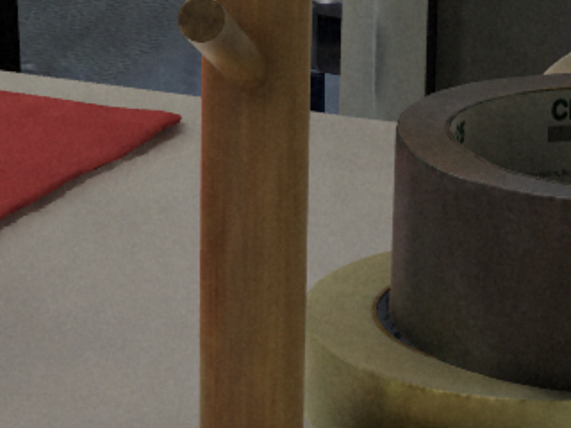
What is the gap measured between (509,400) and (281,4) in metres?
0.152

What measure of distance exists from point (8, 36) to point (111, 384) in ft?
2.017

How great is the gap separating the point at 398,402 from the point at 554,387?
0.037m

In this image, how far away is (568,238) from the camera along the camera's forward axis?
839mm

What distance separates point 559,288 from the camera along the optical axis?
0.843m

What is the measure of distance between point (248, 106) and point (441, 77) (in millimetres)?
1002

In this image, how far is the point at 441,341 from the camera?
0.866 metres

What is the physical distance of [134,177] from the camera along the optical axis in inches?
42.30

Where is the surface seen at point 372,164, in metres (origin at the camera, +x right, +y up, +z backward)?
(0.026, 0.015, -1.090)

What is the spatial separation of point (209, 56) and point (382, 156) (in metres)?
0.422

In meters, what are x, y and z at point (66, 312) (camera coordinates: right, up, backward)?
(-0.059, -0.027, -0.965)

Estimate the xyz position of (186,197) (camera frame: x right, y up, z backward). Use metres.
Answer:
(-0.029, 0.005, -1.058)

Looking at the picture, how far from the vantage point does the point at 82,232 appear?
102.7cm

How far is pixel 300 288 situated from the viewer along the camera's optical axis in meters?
0.760

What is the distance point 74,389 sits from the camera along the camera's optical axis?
0.913 m

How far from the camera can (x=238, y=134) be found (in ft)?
2.436

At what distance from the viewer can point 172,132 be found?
1.116 m
